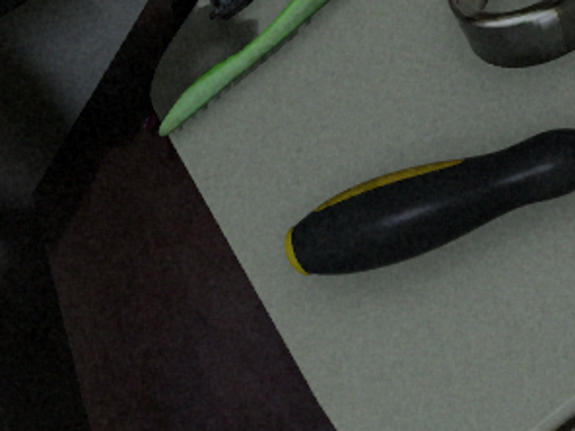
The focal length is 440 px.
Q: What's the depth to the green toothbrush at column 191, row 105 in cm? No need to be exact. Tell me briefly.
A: Estimated at 21cm.
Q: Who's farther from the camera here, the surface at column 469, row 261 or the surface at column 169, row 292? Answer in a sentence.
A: The surface at column 169, row 292, it's more distant.
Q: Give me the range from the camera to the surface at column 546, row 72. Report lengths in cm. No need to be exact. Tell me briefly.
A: Somewhere near 11cm.
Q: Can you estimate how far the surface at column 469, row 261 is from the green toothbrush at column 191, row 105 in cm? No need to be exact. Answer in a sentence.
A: They're about 15cm apart.
